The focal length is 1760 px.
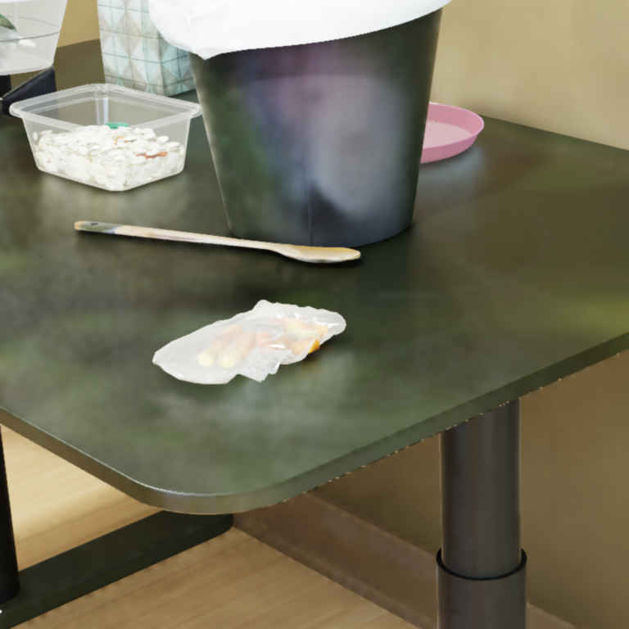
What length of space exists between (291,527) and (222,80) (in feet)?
3.53

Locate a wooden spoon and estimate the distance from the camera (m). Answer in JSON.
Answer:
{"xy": [319, 254], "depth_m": 1.561}

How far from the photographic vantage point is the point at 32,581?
238.8 cm

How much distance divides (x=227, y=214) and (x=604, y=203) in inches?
14.09

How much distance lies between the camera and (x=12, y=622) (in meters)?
2.33

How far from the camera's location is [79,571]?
7.904 ft

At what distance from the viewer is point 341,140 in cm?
152.6

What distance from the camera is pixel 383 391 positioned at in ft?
4.24

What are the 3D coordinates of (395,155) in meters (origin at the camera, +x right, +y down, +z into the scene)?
(0.071, -0.141, 1.562)

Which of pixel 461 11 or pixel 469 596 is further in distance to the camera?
pixel 461 11

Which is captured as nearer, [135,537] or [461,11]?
[461,11]

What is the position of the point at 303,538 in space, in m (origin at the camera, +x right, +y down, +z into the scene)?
(-0.015, 0.313, 2.465)

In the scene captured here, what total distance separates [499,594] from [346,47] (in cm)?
48.8

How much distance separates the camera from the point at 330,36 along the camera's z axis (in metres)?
1.46

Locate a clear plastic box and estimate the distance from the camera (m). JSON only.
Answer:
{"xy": [156, 156], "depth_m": 1.781}

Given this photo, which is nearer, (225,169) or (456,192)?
(225,169)

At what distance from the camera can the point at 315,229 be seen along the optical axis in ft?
5.15

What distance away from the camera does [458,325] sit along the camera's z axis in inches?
55.31

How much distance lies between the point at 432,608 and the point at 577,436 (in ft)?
1.30
